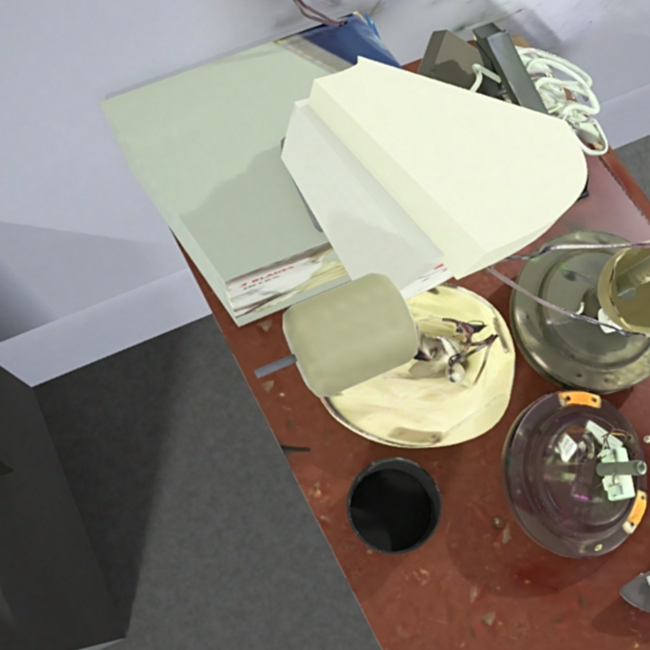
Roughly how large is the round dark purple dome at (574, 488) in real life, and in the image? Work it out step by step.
Actual span: about 20.0 cm
Edges: (574, 390), (574, 557)
Span in the image = 557 - 390 = 167 px
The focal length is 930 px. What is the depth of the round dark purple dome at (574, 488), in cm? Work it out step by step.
Depth = focal length * actual span / span in the image = 930 * 20.0 / 167 = 111.4 cm
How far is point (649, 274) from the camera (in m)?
1.02
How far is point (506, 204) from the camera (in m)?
0.89
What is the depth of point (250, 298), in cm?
112.0
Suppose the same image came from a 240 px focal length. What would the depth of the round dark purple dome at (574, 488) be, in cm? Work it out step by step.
Depth = focal length * actual span / span in the image = 240 * 20.0 / 167 = 28.7 cm
